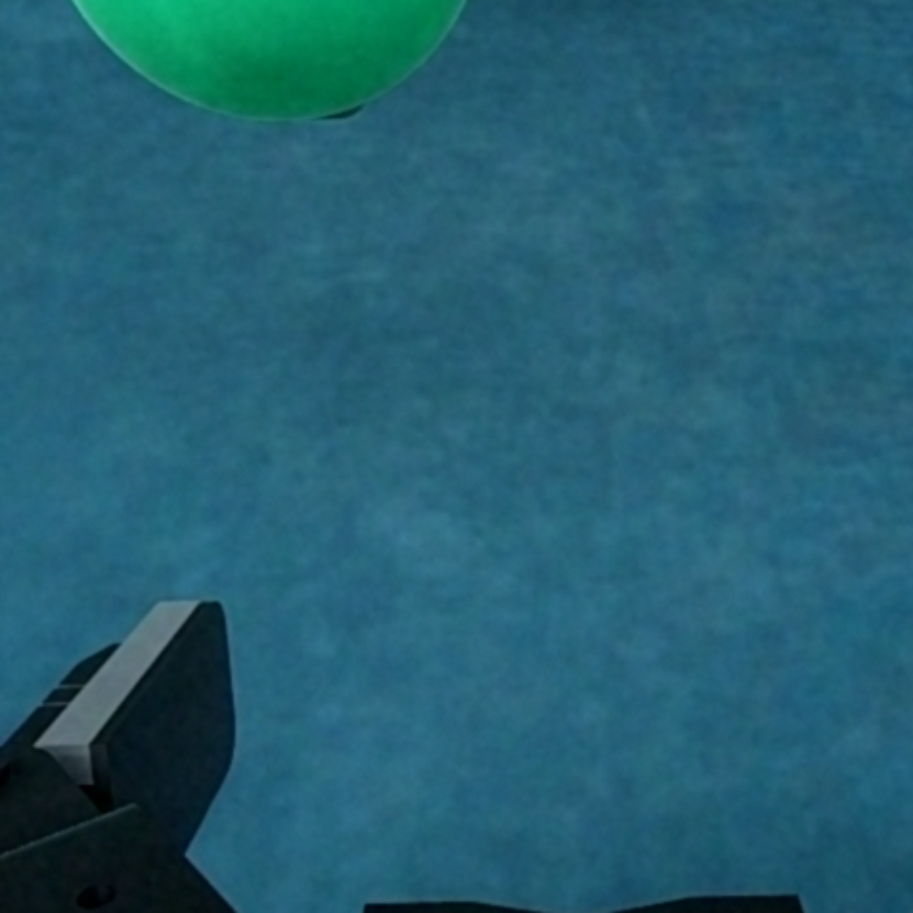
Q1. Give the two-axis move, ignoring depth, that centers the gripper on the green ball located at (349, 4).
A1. Left by 2.9 centimetres, then up by 8.0 centimetres

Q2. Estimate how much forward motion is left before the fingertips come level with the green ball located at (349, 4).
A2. About 1.9 centimetres

